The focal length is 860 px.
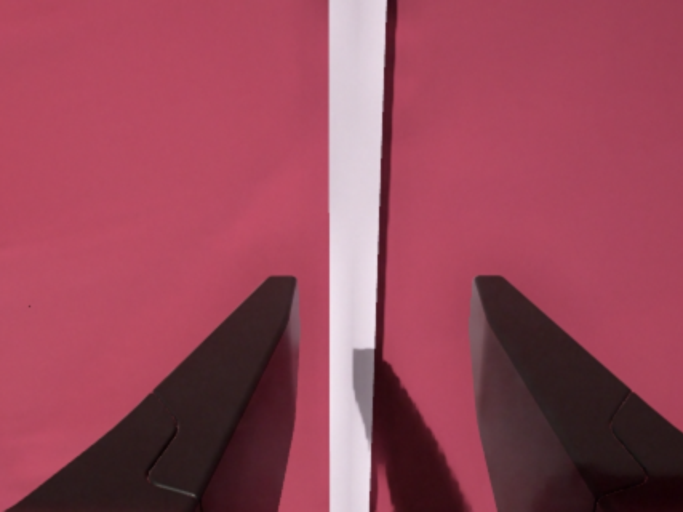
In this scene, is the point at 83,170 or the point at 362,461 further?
the point at 362,461

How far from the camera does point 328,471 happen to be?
0.554 feet

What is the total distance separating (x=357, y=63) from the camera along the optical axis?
0.122 m

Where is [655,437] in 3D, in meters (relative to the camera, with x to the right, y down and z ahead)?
(0.030, 0.018, 0.082)

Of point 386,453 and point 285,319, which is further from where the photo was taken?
point 386,453

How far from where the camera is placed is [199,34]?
12.3 centimetres

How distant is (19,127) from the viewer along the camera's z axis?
0.428 ft

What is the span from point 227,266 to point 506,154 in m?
0.049

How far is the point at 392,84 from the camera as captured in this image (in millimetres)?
126

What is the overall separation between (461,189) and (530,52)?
0.024 meters

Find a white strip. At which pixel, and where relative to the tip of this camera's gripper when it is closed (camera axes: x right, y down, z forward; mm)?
(352,439), offset (-4, 27, 36)

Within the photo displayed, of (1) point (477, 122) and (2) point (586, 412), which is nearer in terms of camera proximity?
(2) point (586, 412)

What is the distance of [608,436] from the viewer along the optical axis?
82 mm

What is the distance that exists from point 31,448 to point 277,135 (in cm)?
8.2

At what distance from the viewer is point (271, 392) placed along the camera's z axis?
10.1 centimetres

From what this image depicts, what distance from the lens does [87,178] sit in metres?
0.135

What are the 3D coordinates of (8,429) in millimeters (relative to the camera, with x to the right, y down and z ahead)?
(-63, 33, 163)
